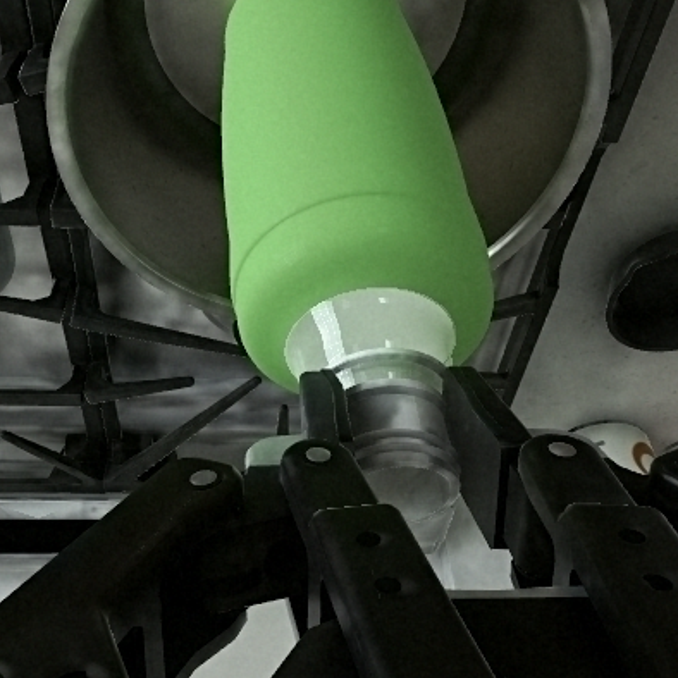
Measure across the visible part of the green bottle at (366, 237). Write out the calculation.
Physical span ~ 6.1 cm
Endpoints: (230, 246), (481, 230)
Span in the image = sqrt((481 - 230)**2 + (246 - 230)**2) = 252 px
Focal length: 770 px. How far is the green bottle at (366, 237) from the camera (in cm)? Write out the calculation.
Depth = focal length * physical span / span in the image = 770 * 6.1 / 252 = 18.6 cm
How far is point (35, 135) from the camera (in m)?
0.396
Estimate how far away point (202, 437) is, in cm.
59.8
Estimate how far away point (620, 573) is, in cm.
8.6
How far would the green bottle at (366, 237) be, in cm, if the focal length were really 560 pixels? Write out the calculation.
Depth = focal length * physical span / span in the image = 560 * 6.1 / 252 = 13.6 cm
